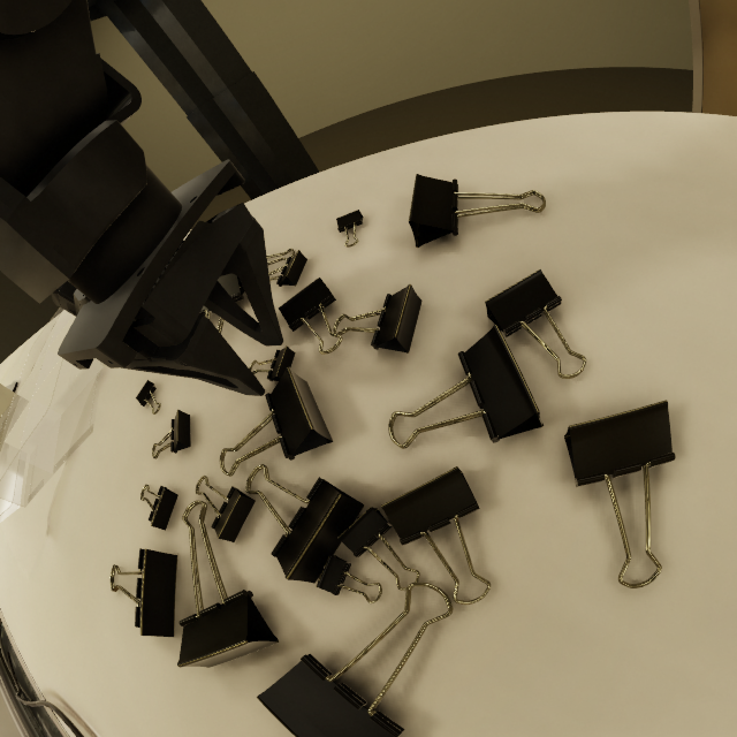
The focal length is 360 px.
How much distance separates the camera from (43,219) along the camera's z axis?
0.230 ft

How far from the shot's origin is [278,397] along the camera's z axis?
0.181m

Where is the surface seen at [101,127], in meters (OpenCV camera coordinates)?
(-0.088, -0.080, 0.077)

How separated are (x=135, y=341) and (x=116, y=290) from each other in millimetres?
27

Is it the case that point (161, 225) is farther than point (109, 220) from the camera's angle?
Yes

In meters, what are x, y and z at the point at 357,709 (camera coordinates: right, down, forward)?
(-0.004, 0.126, 0.091)

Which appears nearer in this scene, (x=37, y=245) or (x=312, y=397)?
(x=37, y=245)

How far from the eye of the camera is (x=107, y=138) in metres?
0.079

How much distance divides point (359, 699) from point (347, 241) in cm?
25.9

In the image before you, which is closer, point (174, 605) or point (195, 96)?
point (174, 605)

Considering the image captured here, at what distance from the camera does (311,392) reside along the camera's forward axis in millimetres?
187

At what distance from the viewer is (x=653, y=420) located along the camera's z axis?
99 mm

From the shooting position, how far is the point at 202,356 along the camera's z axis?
12.8cm

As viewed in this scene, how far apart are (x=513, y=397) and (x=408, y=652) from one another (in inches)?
4.04

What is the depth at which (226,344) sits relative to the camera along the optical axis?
0.145 meters

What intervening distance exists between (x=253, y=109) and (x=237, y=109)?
2.9 centimetres

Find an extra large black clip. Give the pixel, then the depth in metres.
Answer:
(442, 196), 0.210 metres

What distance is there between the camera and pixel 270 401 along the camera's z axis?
0.182 m
